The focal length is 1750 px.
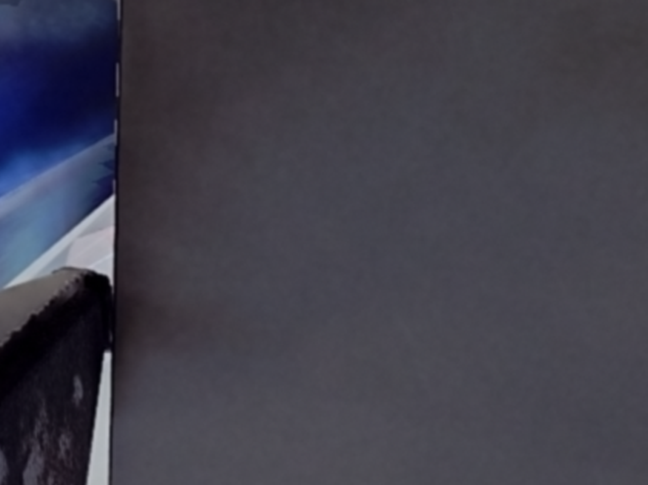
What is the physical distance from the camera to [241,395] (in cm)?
10.5

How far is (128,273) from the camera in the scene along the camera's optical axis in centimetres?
10.0

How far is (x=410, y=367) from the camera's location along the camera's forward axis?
103 millimetres

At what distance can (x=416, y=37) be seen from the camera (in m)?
0.091

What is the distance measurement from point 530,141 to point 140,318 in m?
0.025

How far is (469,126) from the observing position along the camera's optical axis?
9.4 centimetres

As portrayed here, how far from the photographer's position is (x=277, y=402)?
0.105 m

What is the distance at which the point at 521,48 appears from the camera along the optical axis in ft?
0.299

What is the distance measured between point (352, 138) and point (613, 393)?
0.076ft

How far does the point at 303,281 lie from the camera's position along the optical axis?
0.329 feet

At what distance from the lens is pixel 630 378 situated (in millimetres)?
103

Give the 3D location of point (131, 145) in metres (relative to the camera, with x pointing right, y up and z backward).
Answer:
(-0.011, 0.005, -0.096)

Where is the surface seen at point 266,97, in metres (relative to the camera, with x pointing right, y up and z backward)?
(-0.003, 0.008, -0.094)

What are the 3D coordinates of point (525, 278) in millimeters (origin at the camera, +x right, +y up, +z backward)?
(11, -2, -99)
